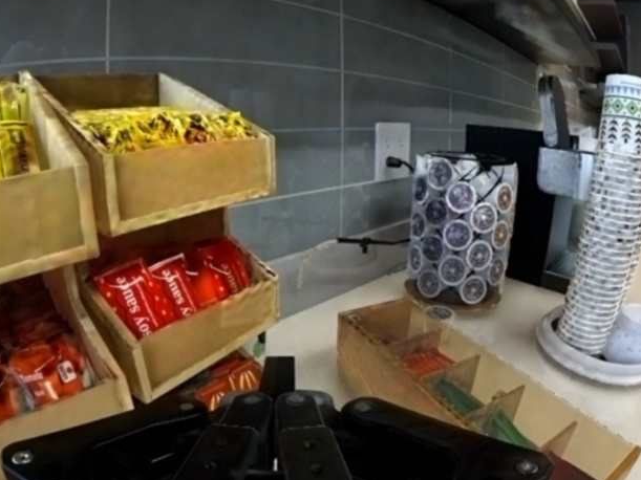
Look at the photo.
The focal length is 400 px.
Query: Relative to the camera, is the point at (519, 353) farther off than the red ketchup packet at (34, 383)?
Result: Yes
Query: Taking the point at (418, 378) as the closer one, how much farther is the point at (299, 248)?
Result: 31.8 centimetres
Query: What's the depth to the point at (515, 365)?
Result: 52.1 centimetres
